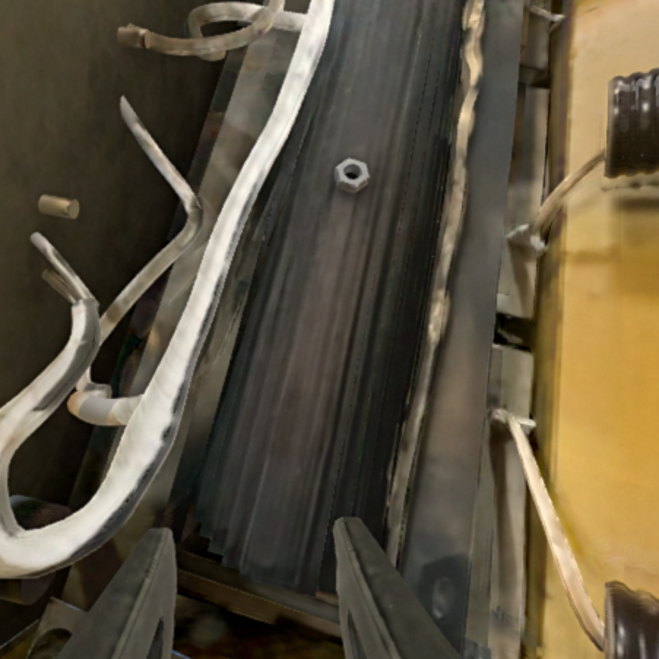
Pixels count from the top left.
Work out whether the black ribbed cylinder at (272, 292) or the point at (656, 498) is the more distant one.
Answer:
the point at (656, 498)
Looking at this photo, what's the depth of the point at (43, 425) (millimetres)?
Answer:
~246 millimetres
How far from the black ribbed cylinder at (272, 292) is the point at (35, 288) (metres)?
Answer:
~0.130 metres
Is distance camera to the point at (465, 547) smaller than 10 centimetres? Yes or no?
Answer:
no
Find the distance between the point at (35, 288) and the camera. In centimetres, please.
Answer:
~20.2 centimetres
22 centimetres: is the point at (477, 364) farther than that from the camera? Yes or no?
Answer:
yes
